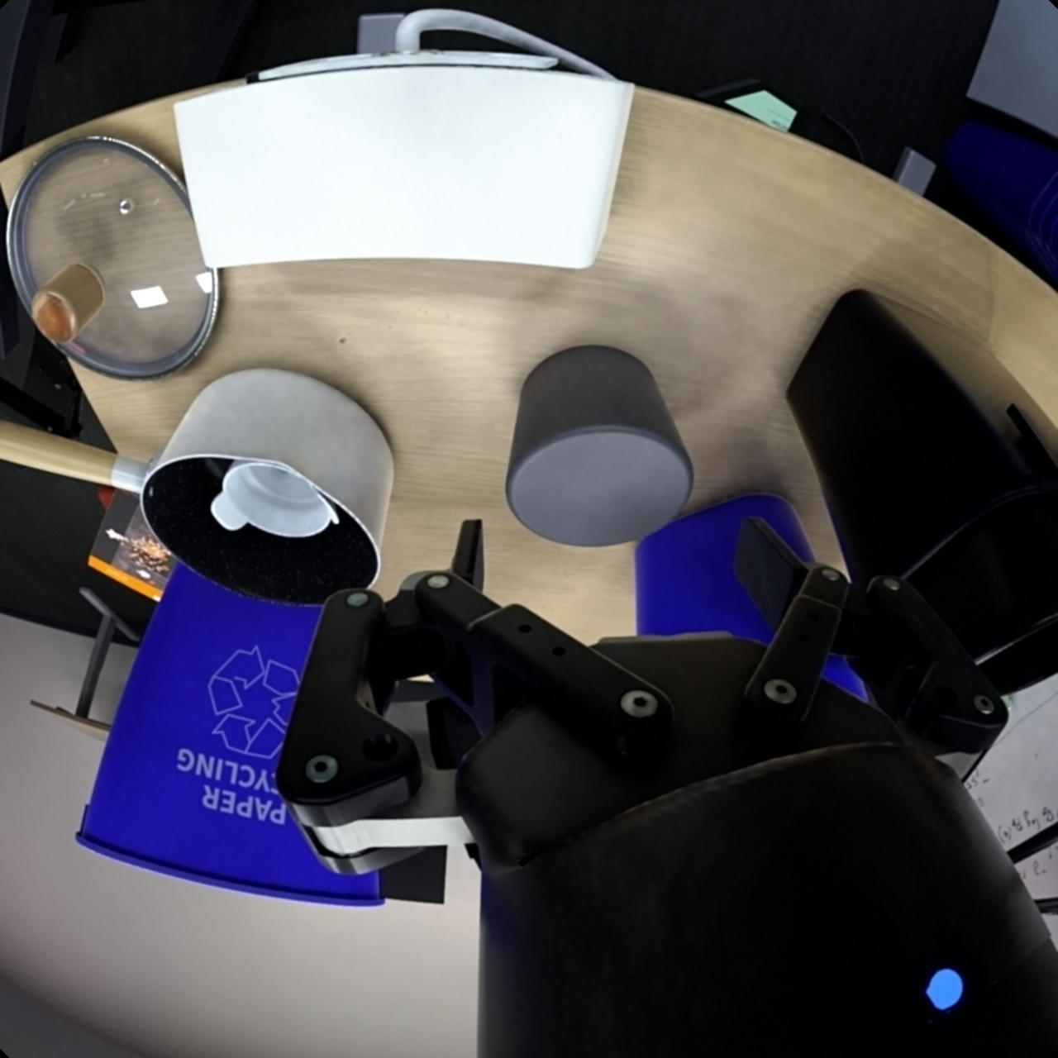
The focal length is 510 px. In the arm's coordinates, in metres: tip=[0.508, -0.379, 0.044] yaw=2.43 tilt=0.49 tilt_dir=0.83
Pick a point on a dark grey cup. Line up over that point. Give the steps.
Dark grey cup: pixel (591, 485)
Where the gripper would land: (580, 313)
Gap right in the image ≈ 0.004 m
Gap up in the image ≈ -0.052 m
Image right, in the arm's axes = (cos(yaw), sin(yaw)) = (cos(2.43), sin(2.43)) = (-0.757, 0.653)
Image up, in the arm's axes = (-sin(yaw), cos(yaw)) = (-0.653, -0.757)
Move = gap right * image right + gap up * image up = 0.004 * (-0.757, 0.653) + (-0.052) * (-0.653, -0.757) = (0.031, 0.042) m
Goal = tip + move = (0.508, -0.379) + (0.031, 0.042) = (0.539, -0.337) m
Length of the move = sqrt(0.031^2 + 0.042^2) = 0.052 m
Lined up before the move (within 0.02 m)? 0.052 >= 0.02, so no
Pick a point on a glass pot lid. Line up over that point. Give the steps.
Glass pot lid: pixel (132, 238)
Where the gripper would land: (580, 313)
Gap right in the image ≈ -0.231 m
Gap up in the image ≈ 0.083 m
Image right, in the arm's axes = (cos(yaw), sin(yaw)) = (cos(2.43), sin(2.43)) = (-0.757, 0.653)
Image up, in the arm's axes = (-sin(yaw), cos(yaw)) = (-0.653, -0.757)
Move = gap right * image right + gap up * image up = -0.231 * (-0.757, 0.653) + 0.083 * (-0.653, -0.757) = (0.121, -0.214) m
Goal = tip + move = (0.508, -0.379) + (0.121, -0.214) = (0.629, -0.593) m
Length of the move = sqrt(0.121^2 + (-0.214)^2) = 0.246 m
Lined up before the move (within 0.02 m)? 0.246 >= 0.02, so no
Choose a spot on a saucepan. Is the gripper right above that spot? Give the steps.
Saucepan: pixel (349, 476)
Where the gripper would land: (580, 313)
Gap right in the image ≈ -0.127 m
Gap up in the image ≈ -0.065 m
Image right, in the arm's axes = (cos(yaw), sin(yaw)) = (cos(2.43), sin(2.43)) = (-0.757, 0.653)
Image up, in the arm's axes = (-sin(yaw), cos(yaw)) = (-0.653, -0.757)
Move = gap right * image right + gap up * image up = -0.127 * (-0.757, 0.653) + (-0.065) * (-0.653, -0.757) = (0.139, -0.034) m
Goal = tip + move = (0.508, -0.379) + (0.139, -0.034) = (0.647, -0.413) m
Length of the move = sqrt(0.139^2 + (-0.034)^2) = 0.143 m
Lined up (within 0.02 m)? 0.143 >= 0.02, so no
